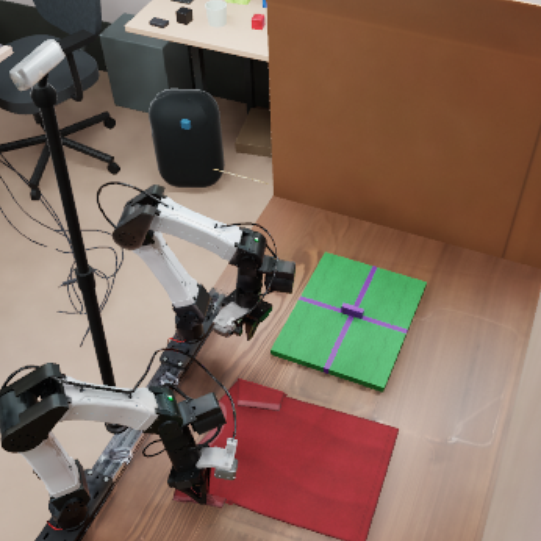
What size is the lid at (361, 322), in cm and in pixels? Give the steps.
Physical span: about 29.2 cm
Edges: (297, 300), (405, 337)
Span in pixels = sqrt((405 - 297)^2 + (337 - 300)^2) = 114 px
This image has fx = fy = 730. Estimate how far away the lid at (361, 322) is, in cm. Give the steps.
Distance = focal length * physical span / span in pixels = 730 * 29.2 / 114 = 187.0 cm
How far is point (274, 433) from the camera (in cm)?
162.0
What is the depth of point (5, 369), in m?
2.640
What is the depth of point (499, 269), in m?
1.990
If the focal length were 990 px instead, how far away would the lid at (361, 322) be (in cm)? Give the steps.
Distance = focal length * physical span / span in pixels = 990 * 29.2 / 114 = 253.6 cm
